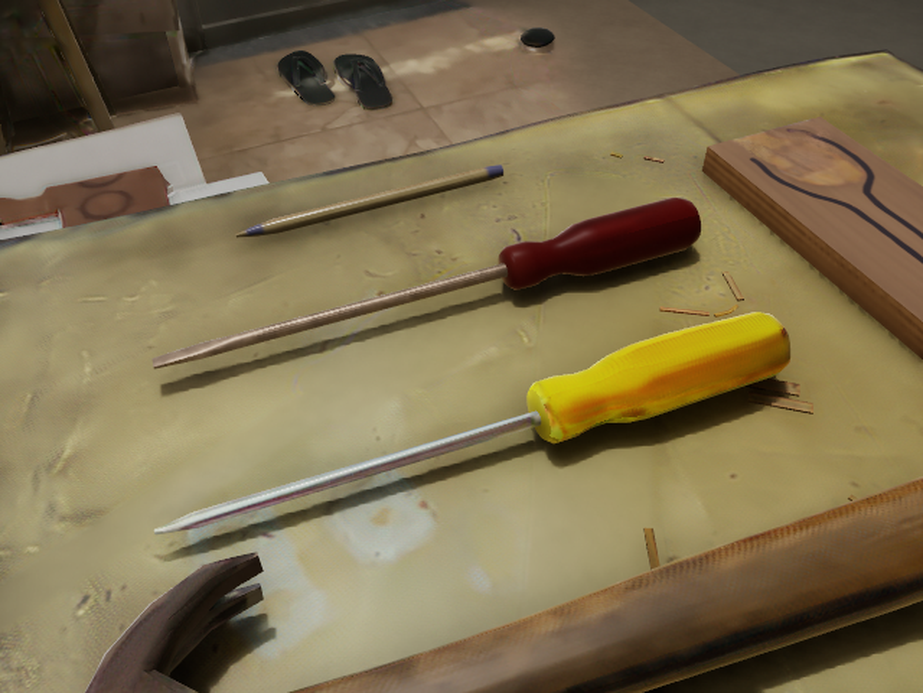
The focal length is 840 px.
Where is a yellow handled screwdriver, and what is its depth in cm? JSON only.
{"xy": [671, 358], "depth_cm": 30.5}
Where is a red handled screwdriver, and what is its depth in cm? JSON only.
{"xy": [641, 241], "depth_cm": 37.1}
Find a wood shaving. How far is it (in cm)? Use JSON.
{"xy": [753, 399], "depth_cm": 32.7}
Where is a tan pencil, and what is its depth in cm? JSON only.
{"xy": [466, 181], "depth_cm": 42.6}
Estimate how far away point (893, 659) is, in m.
0.25
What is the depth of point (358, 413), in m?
0.32
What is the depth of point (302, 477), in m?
0.30
